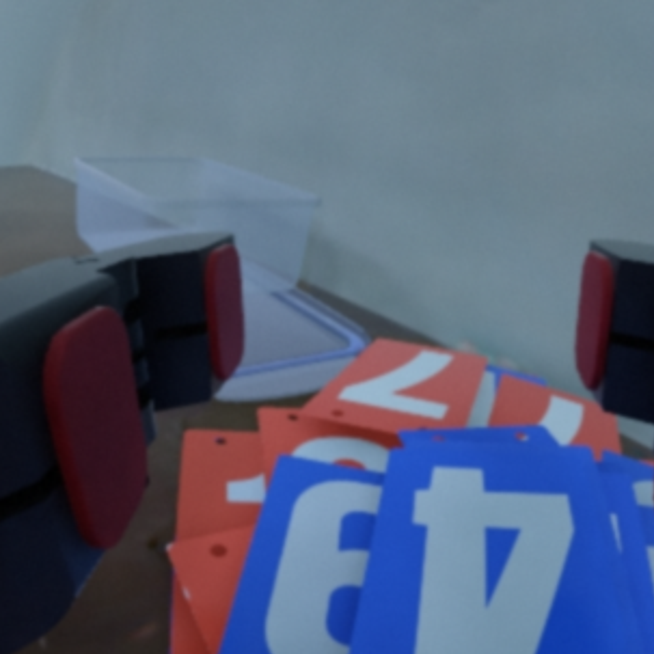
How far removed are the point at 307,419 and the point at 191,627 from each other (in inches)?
5.59

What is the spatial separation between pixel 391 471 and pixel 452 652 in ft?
0.279

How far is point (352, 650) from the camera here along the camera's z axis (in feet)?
0.445

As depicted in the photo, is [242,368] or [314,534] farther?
[242,368]

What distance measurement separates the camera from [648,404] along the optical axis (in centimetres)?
11.5

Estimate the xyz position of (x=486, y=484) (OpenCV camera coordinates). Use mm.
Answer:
(59, 58, 196)

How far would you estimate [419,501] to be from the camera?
191 mm

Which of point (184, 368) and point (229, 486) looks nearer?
point (184, 368)

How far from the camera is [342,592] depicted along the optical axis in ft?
0.574

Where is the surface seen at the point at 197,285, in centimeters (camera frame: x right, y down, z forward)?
(-3.1, -1.0, 13.2)

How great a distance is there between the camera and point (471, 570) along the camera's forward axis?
0.519 feet

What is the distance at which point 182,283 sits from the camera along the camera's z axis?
13.0cm

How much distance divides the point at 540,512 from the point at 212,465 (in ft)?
0.470

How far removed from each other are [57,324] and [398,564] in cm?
13.3

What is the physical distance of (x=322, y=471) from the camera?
23.6 cm

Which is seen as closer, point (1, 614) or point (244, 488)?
point (1, 614)

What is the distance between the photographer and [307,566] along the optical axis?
184mm
